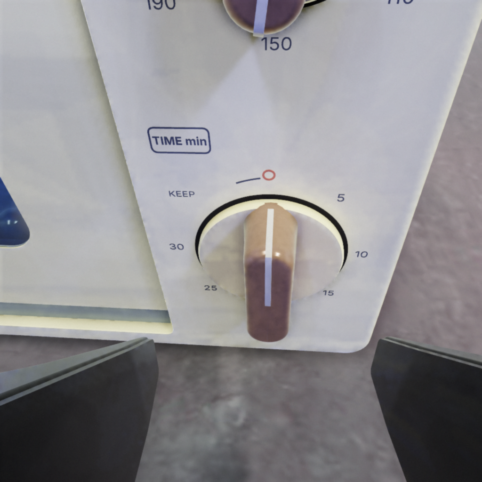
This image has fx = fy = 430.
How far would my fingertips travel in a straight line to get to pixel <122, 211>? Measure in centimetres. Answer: 5.0
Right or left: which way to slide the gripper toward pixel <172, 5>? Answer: left
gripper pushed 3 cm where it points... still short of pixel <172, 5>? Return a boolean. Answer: false
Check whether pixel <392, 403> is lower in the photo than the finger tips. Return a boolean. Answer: true
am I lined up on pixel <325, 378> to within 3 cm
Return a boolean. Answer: false
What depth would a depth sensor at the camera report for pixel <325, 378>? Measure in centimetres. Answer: 16.5
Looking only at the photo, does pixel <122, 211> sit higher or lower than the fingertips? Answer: higher
